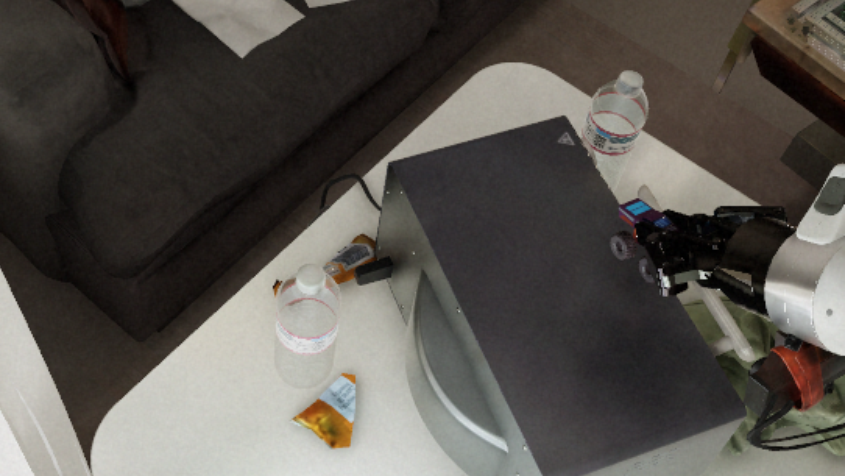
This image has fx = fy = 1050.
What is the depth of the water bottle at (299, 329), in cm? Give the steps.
True size ≈ 6.3 cm
Edge pixels: (274, 328), (338, 331)
Apparent size = √((338 - 274)² + (331 - 328)²) = 64 px
Distance = focal length × true size / apparent size = 1050 × 6.3 / 64 = 103.4 cm
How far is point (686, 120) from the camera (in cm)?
237.1
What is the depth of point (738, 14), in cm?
257.9
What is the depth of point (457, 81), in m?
2.40
